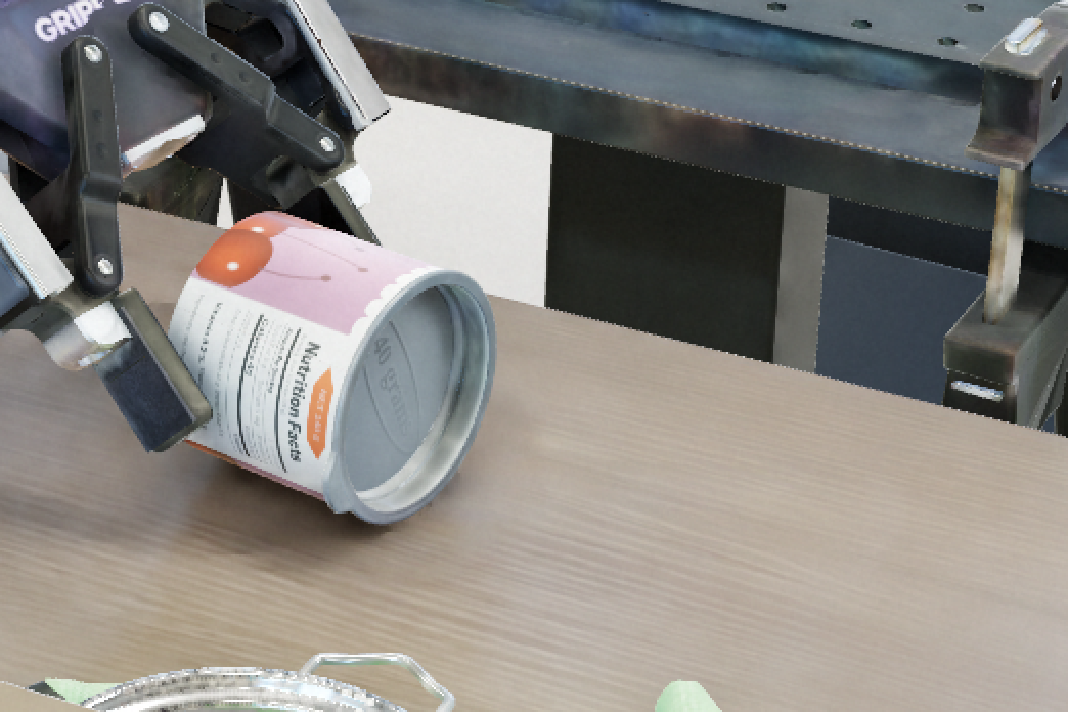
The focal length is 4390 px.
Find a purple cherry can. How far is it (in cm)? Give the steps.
Pixel: (262, 383)
Opposite edges: (221, 457), (337, 231)
Size in pixels = √((337 - 221)² + (457 - 231)²) = 254 px
Physical size ≈ 6.3 cm
Distance = focal length · physical size / size in pixels = 4390 · 6.3 / 254 = 108.9 cm
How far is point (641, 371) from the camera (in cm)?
116.7
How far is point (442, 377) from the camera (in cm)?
110.9
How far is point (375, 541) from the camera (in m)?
1.09
